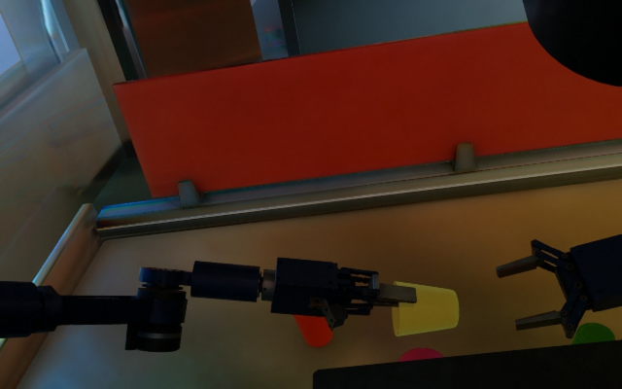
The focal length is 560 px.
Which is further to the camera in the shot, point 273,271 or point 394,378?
point 273,271

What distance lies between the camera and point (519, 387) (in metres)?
0.196

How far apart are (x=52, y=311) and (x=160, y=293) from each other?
0.136 metres

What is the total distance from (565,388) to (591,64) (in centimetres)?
13.4

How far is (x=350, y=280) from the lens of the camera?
2.401 feet

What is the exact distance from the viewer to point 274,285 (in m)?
0.732

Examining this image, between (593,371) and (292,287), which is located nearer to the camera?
(593,371)

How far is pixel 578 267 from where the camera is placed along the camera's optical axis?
2.449ft

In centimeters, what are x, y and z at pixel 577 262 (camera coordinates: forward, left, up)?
(74.8, -35.7, -9.0)

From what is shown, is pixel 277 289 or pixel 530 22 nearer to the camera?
pixel 530 22

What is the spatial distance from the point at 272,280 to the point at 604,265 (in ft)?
1.434

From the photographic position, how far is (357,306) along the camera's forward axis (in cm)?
76.3

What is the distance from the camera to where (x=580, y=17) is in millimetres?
94

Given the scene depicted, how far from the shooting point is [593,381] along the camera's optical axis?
19.3 centimetres

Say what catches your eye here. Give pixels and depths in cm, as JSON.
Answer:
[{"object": "yellow plastic cup", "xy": [409, 319], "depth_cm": 76.3}]

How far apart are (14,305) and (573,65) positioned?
23.70 inches

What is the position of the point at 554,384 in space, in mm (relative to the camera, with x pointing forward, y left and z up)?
(194, -85, -66)

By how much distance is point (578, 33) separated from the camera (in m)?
0.097
